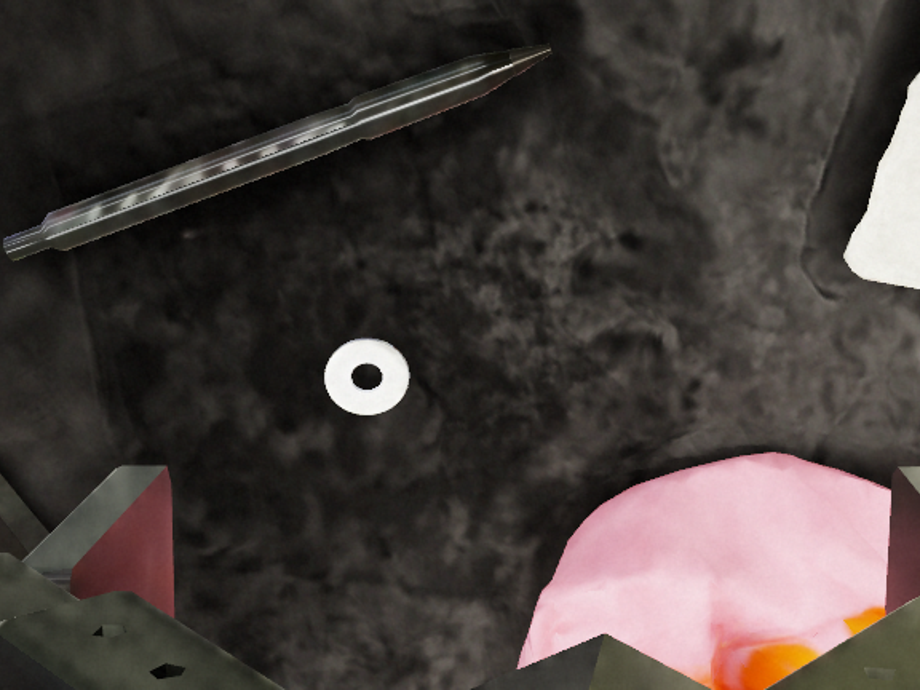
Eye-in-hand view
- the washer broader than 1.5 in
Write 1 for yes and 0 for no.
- 0
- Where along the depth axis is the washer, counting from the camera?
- Maybe 15.1 in.
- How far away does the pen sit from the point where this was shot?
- I'd say 14.1 in.
